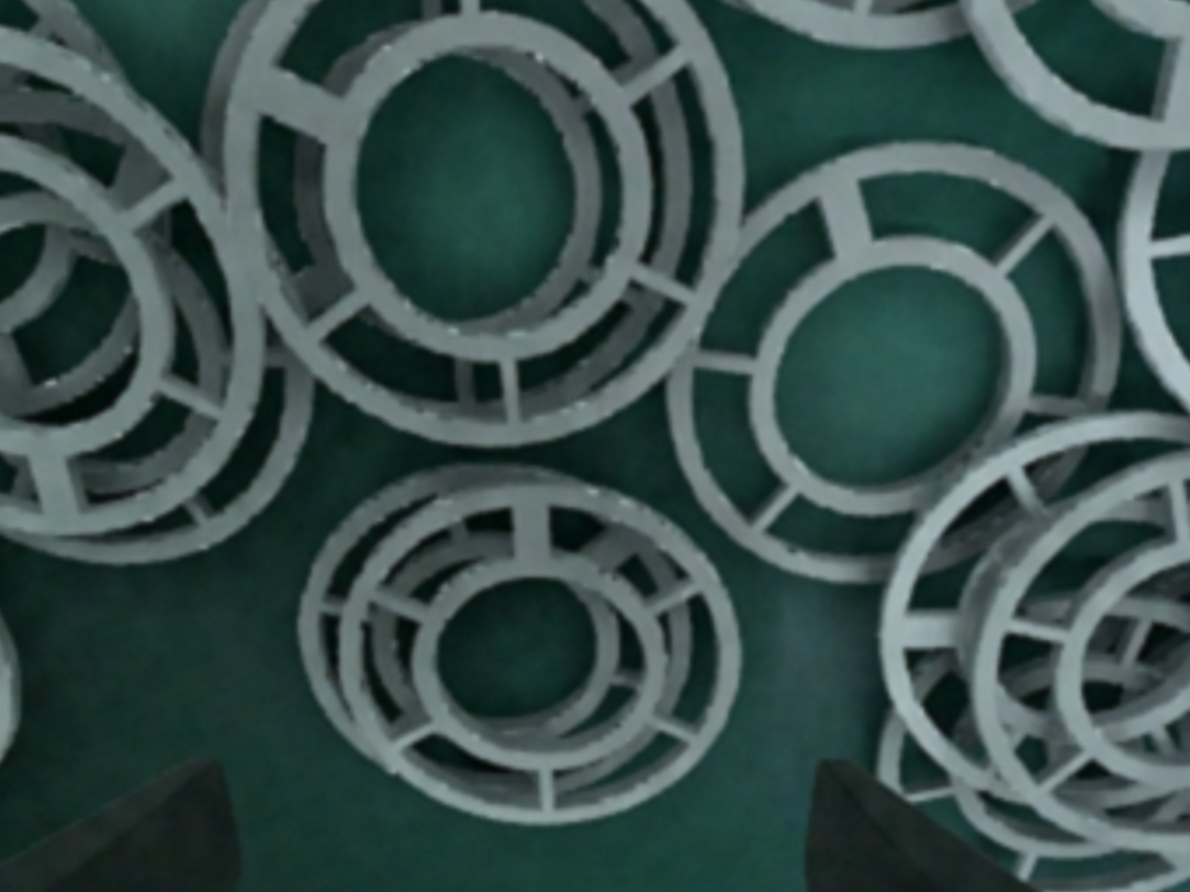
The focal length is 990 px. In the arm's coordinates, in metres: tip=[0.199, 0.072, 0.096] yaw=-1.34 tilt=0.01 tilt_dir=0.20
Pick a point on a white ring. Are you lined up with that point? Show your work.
White ring: pixel (526, 501)
Spot straight below the gripper: (536, 607)
Gap right in the image ≈ -0.001 m
Gap up in the image ≈ 0.020 m
Image right, in the arm's axes = (cos(yaw), sin(yaw)) = (cos(-1.34), sin(-1.34)) = (0.229, -0.973)
Image up, in the arm's axes = (-sin(yaw), cos(yaw)) = (0.973, 0.229)
Move = gap right × image right + gap up × image up = -0.001 × (0.229, -0.973) + 0.020 × (0.973, 0.229) = (0.019, 0.006) m
Goal = tip + move = (0.199, 0.072) + (0.019, 0.006) = (0.218, 0.078) m
Length of the move = √(0.019² + 0.006²) = 0.01992 m
Lined up (within 0.02 m)? 0.01992 < 0.02, so yes
